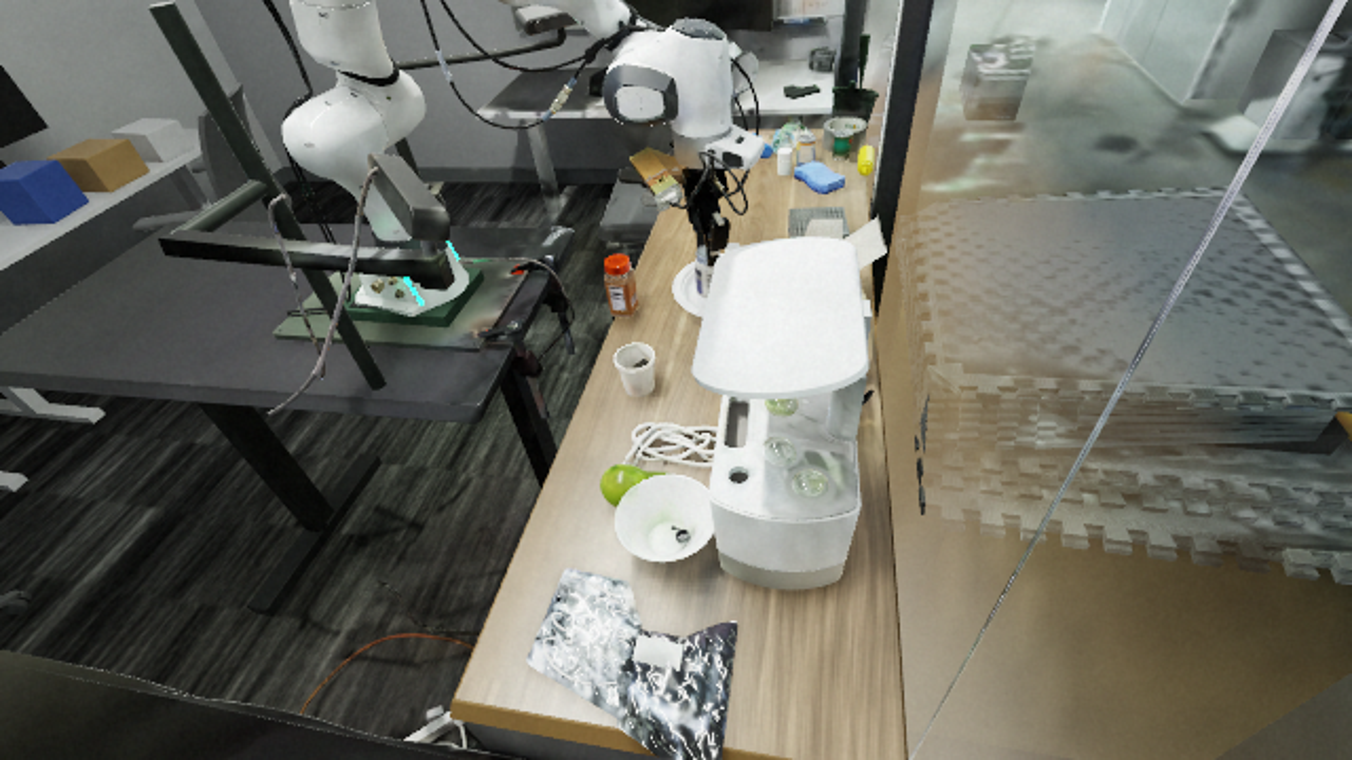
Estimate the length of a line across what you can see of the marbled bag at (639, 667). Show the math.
Physical span ~ 21.8 cm
Opposite edges: (538, 630), (728, 701)
Span in pixels = sqrt((728 - 538)**2 + (701 - 630)**2) = 203 px
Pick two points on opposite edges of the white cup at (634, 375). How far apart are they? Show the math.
Physical span ~ 8.0 cm
Opposite edges: (634, 344), (634, 396)
Span in pixels = 396 - 344 = 52 px
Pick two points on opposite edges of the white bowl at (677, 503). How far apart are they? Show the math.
Physical span ~ 10.3 cm
Opposite edges: (664, 475), (664, 561)
Span in pixels = 561 - 475 = 86 px
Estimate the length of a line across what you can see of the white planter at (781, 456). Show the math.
Physical span ~ 14.8 cm
Opposite edges: (714, 459), (853, 453)
Span in pixels = sqrt((853 - 714)**2 + (459 - 453)**2) = 139 px
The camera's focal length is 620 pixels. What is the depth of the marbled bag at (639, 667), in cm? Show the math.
Distance = focal length * physical span / span in pixels = 620 * 21.8 / 203 = 66.6 cm
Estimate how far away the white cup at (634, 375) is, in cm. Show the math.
Distance = focal length * physical span / span in pixels = 620 * 8.0 / 52 = 95.4 cm
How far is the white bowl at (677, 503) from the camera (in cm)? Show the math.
Distance = focal length * physical span / span in pixels = 620 * 10.3 / 86 = 74.3 cm
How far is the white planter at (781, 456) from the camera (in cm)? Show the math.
Distance = focal length * physical span / span in pixels = 620 * 14.8 / 139 = 66.0 cm
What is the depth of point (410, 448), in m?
2.393
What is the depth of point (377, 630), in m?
1.856
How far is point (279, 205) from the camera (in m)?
0.875
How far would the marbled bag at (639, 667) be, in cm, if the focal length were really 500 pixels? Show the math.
Distance = focal length * physical span / span in pixels = 500 * 21.8 / 203 = 53.7 cm
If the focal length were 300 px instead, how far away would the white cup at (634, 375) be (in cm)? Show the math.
Distance = focal length * physical span / span in pixels = 300 * 8.0 / 52 = 46.2 cm
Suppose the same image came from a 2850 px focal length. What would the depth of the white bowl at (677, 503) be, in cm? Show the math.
Distance = focal length * physical span / span in pixels = 2850 * 10.3 / 86 = 341.3 cm
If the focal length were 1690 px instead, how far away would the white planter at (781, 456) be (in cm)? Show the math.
Distance = focal length * physical span / span in pixels = 1690 * 14.8 / 139 = 179.9 cm
